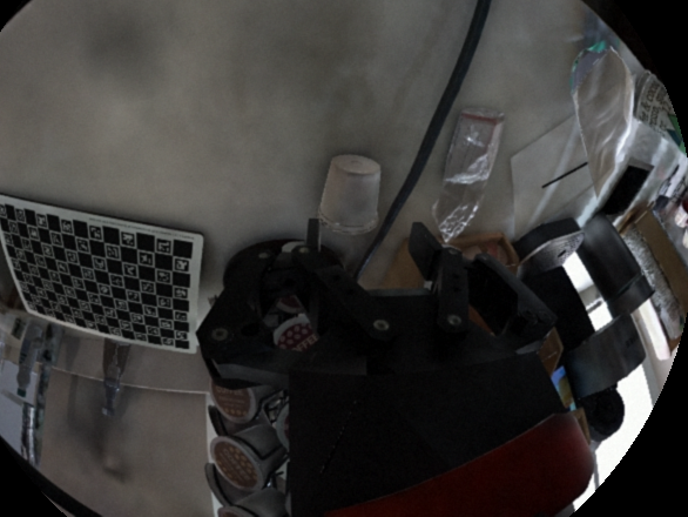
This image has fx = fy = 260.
[request] my fingertips and the spot at (275, 186), less than 4 cm apart? Write 1 for yes and 0 for no.
[reply] 0
[request] Is the small plastic bag @ (481, 128) right of the gripper or left of it?
[reply] Right
[request] tool tip to the spot at (389, 116), in tool frame
Give it in cm. No need to be exact.
[reply] 2 cm to the right, 7 cm up and 4 cm forward
[request] Am I closer to the spot at (554, 209) or to the white pod @ (355, 215)?
[reply] The white pod @ (355, 215)
[request] Seen from my wrist camera, is the small plastic bag @ (481, 128) above or below my line, and how far in cm? No need to be exact.
[reply] 8 cm up
[request] What's the distance to the small plastic bag @ (481, 128) from the camera position in cm? No need to be exact.
[reply] 17 cm
